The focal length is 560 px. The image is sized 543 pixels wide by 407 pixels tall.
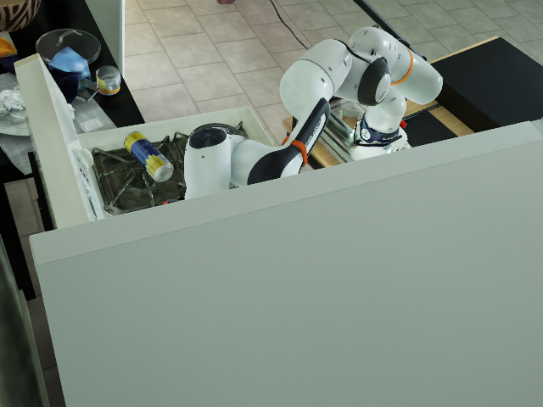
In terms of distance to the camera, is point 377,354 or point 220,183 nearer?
point 377,354

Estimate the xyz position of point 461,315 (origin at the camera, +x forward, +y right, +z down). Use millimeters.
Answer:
(568, 193, 114)

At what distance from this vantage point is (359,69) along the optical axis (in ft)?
4.17

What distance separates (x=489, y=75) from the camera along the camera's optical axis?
2150 millimetres

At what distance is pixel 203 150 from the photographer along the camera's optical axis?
1002 mm

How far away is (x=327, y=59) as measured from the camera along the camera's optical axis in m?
1.19

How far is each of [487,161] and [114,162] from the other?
1037 millimetres

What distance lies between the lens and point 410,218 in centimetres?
64.3

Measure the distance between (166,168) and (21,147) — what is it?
0.57 meters

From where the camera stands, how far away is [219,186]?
3.401 ft

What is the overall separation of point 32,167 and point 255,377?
1.15 metres

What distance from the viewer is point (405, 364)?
1.717ft

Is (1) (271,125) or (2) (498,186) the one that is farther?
(1) (271,125)

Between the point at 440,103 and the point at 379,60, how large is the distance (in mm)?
904

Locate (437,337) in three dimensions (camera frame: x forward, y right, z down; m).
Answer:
(0.547, 0.162, 0.131)

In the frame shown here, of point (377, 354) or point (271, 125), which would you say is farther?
point (271, 125)

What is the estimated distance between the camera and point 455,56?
2.20 meters
